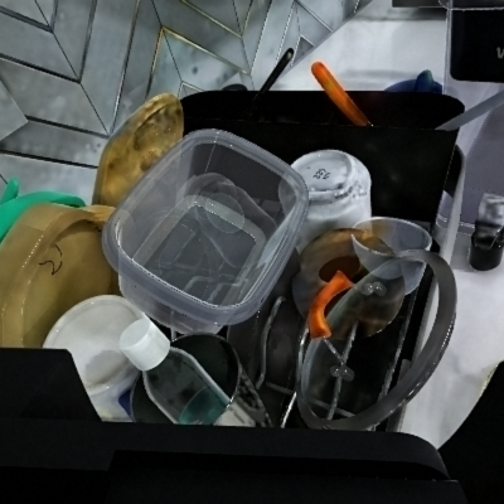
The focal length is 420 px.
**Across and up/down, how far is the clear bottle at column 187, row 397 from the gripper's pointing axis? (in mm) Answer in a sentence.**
The sideways and vertical offset from the gripper's axis to the clear bottle at column 187, row 397 is 42 mm to the left and 64 mm down.

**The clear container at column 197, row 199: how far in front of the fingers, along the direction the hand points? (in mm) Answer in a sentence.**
In the pointing direction, the distance still to close between the jaws and the clear container at column 197, row 199 is 246 mm.

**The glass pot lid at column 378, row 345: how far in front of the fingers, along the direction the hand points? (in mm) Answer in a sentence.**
In the pointing direction, the distance still to close between the jaws and the glass pot lid at column 378, row 345 is 105 mm.

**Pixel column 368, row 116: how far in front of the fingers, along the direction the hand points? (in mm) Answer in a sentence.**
In the pointing direction, the distance still to close between the jaws and pixel column 368, row 116 is 332 mm.

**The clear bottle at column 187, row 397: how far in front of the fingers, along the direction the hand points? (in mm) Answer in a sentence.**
In the pointing direction, the distance still to close between the jaws and the clear bottle is 77 mm.

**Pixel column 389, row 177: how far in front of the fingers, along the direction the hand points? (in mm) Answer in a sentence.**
In the pointing direction, the distance still to close between the jaws and pixel column 389, row 177 is 284 mm.

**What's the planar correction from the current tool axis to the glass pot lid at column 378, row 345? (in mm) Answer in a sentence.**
The sideways and vertical offset from the gripper's axis to the glass pot lid at column 378, row 345 is 73 mm to the right and 42 mm down.

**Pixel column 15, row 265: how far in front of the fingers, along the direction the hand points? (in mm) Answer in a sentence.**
In the pointing direction, the distance still to close between the jaws and pixel column 15, row 265 is 119 mm.

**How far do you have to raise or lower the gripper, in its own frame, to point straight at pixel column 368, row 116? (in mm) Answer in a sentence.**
The up/down move of the end effector in its own frame that lines it up with pixel column 368, row 116 is 58 mm up.

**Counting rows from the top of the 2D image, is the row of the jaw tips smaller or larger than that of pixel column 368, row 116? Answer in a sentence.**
The row number is larger for the jaw tips.

